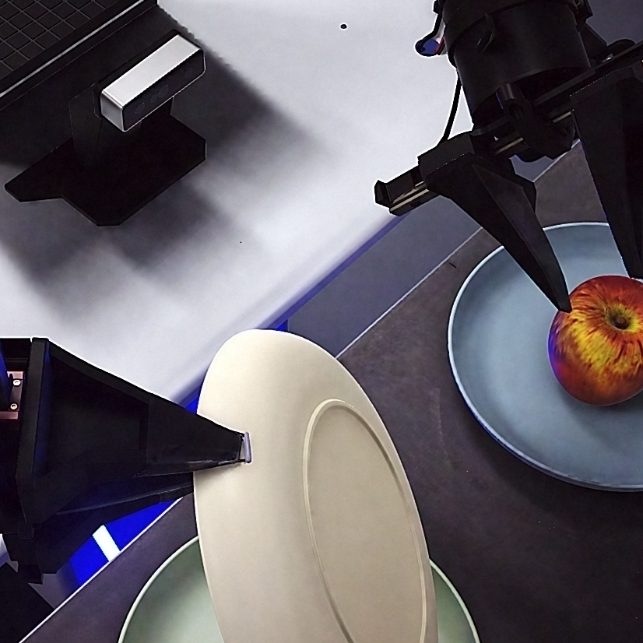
From this vantage point, how far off is the spot at pixel (102,590)? In centimetres, please. Answer: 70.5 centimeters
How far apart, point to point, are the red apple at (591,346) and the cream plate at (286,620)? In centimetres, please. Answer: 34.1 centimeters
Depth of the spot at pixel (110,114) from the viewer? In centimetres, please. Answer: 77.5 centimeters
Estimate depth: the cream plate at (286,620). In centimetres, please. Answer: 44.7 centimeters
what is distance of the red apple at (591,346) to the camera
In centimetres, please. Answer: 73.0 centimeters
Looking at this photo, what's the depth of the spot at pixel (493,352)? In centimetres, please. Answer: 79.8 centimeters
Now determine: the spot at pixel (110,33) or the spot at pixel (441,416), which is farther from the camera? Answer: The spot at pixel (110,33)
